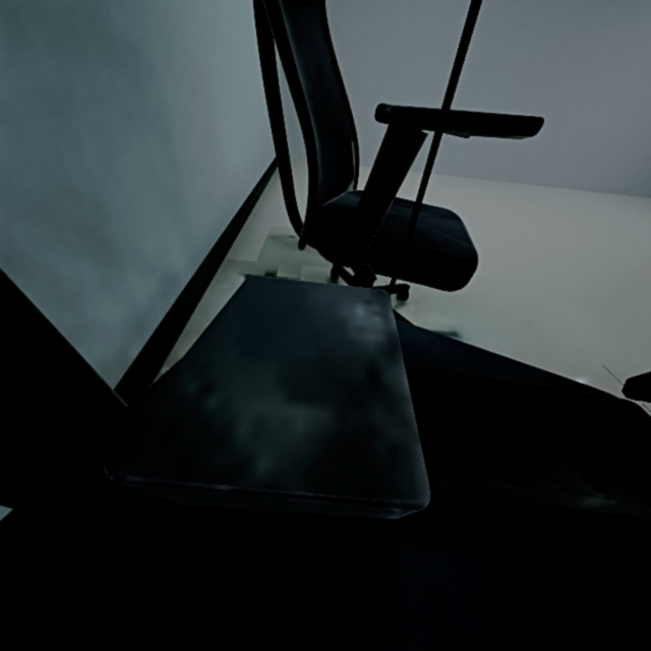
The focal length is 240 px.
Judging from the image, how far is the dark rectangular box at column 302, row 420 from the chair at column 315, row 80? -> Estimated: 94.6 centimeters.
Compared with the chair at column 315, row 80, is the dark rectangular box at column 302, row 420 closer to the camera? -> Yep.
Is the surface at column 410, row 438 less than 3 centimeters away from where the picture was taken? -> Nope.
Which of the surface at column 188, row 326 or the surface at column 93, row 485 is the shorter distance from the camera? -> The closer one is the surface at column 93, row 485.
